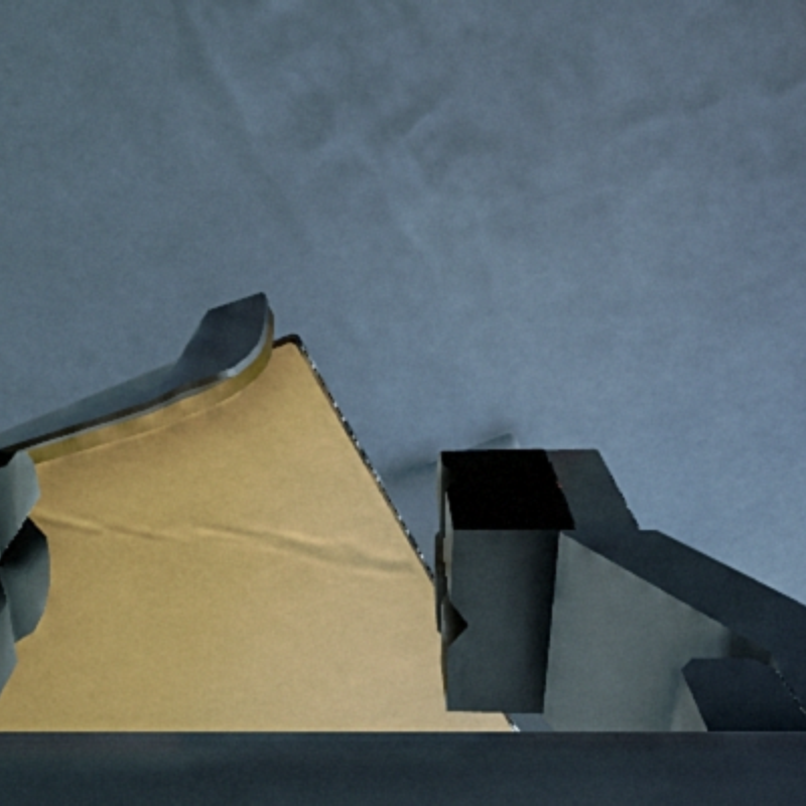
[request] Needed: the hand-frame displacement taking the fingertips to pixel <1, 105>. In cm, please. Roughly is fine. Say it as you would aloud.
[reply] nine centimetres to the left, then two centimetres up, then twenty centimetres forward
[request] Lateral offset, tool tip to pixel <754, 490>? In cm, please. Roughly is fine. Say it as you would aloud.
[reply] fifteen centimetres to the right
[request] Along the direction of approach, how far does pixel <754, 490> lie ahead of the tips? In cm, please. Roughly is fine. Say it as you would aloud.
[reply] twenty-one centimetres
